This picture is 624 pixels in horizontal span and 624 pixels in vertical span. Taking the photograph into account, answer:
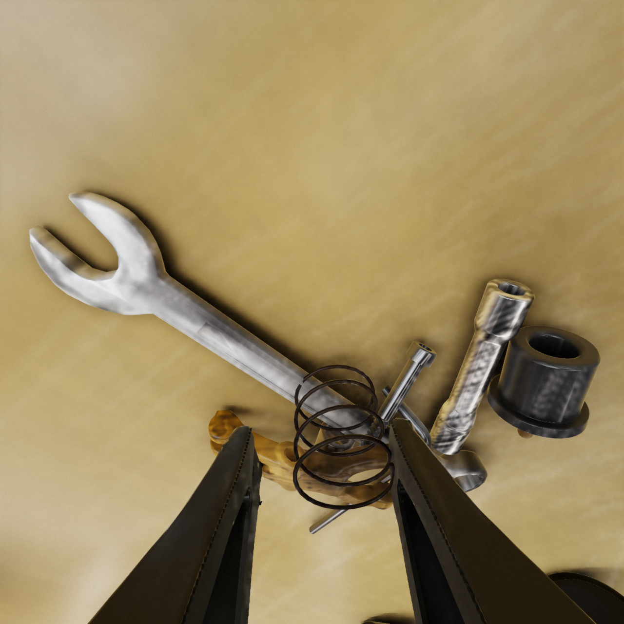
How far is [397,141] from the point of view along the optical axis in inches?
3.39

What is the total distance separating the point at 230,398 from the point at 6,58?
10.7cm

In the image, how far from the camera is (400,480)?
8.8 centimetres

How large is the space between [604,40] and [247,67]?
75 mm

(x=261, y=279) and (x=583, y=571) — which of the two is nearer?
(x=261, y=279)

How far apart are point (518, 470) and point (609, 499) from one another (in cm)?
5.8

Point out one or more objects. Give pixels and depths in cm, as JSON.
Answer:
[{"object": "long silver bolt", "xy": [411, 369], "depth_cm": 11.5}, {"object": "silver combination wrench", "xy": [193, 317], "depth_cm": 10.4}, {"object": "coil spring", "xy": [309, 451], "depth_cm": 9.0}, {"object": "silver extension bar", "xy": [479, 360], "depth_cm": 11.2}, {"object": "dark grey flanged cylinder", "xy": [531, 402], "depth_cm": 10.6}]

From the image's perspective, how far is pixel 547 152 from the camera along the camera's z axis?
0.289 feet

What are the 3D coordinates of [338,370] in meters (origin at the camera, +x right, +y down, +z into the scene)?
(0.009, 0.020, 0.126)

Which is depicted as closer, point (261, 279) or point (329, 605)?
point (261, 279)

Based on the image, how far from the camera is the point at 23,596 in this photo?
0.743 feet

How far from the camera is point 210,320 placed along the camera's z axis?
0.104m

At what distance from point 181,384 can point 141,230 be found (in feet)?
0.195

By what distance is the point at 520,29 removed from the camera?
0.075 metres

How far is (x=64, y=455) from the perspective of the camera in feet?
0.490

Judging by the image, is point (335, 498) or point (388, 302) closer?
point (388, 302)

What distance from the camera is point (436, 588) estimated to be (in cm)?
7.9

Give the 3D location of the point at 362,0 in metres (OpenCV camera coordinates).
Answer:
(0.010, -0.061, 0.072)
